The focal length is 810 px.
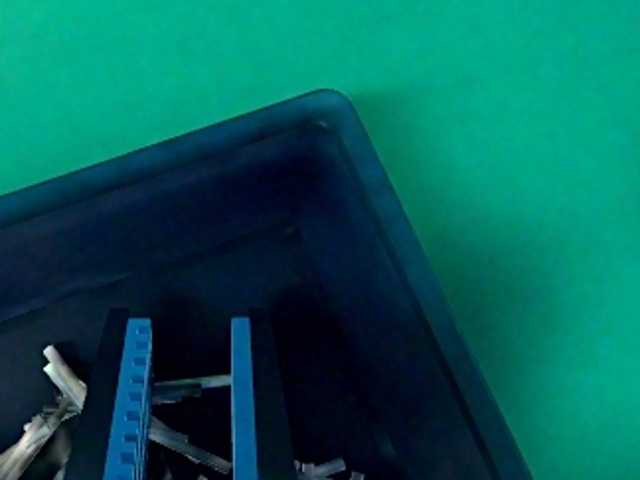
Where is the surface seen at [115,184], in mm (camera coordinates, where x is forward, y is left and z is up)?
(122, 32, 9)

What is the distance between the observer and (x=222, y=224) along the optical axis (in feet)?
0.494

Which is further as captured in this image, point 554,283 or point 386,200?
point 554,283

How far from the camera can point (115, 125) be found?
0.169 m

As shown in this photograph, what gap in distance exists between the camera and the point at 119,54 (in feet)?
0.571

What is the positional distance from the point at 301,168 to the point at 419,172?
3.9 centimetres

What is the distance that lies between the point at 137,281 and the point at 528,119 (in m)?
0.091

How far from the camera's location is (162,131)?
170 millimetres

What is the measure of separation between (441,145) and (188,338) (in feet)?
0.222

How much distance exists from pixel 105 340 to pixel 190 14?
0.083 meters

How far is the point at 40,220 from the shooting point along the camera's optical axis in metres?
0.121

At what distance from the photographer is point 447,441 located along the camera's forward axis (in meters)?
0.126

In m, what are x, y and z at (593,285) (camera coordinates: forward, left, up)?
(0.170, -0.054, -0.009)

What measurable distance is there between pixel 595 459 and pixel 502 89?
77mm

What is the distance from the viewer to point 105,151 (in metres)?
0.167

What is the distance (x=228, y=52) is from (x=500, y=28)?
0.062m

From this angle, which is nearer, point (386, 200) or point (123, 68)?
point (386, 200)

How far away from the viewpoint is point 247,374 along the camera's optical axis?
12.8 centimetres

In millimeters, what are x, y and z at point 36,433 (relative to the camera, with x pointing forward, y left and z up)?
(140, 50, -34)

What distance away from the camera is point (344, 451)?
0.151 meters
